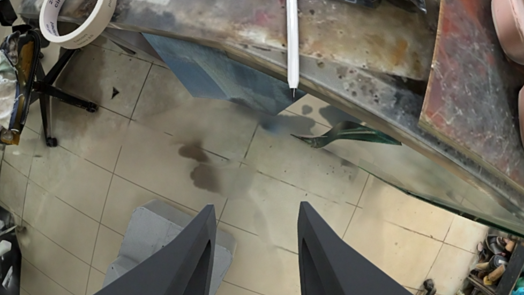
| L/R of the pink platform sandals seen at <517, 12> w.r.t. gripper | Right |
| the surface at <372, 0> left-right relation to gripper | Right |
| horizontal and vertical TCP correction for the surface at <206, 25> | Left 52 mm, up 53 mm |
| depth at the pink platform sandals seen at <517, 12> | 137 mm |
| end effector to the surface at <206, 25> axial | 189 mm |
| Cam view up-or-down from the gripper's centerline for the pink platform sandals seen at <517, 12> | Up |
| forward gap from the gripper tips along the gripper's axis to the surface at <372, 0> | 196 mm |
